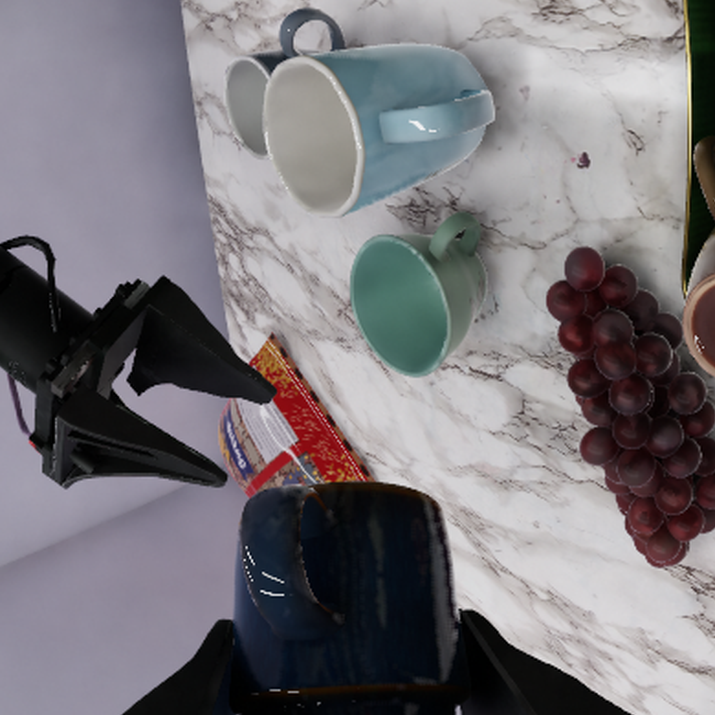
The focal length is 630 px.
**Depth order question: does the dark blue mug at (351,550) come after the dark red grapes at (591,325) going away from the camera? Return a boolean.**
False

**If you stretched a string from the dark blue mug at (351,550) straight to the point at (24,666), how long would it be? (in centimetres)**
Roughly 69.8 centimetres

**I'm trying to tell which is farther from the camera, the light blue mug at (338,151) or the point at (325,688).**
The light blue mug at (338,151)

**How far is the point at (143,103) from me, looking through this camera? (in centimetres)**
Roughly 63.1 centimetres

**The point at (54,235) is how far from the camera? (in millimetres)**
Roughly 627 millimetres

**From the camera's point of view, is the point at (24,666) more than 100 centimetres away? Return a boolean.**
False

